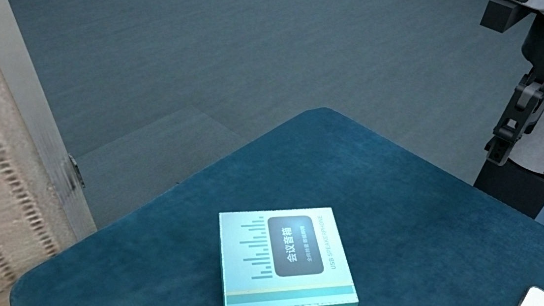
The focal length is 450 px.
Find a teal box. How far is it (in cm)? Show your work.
Location: (286, 297)
Edges: (221, 282), (350, 272)
Apparent size = sqrt((350 - 221)^2 + (282 - 272)^2) = 129 px
Real size: about 15.8 cm
Distance from the camera = focal length * real size / apparent size = 450 * 15.8 / 129 = 55.1 cm
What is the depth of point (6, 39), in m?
0.486
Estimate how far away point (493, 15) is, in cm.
45.3
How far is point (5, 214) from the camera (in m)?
0.613
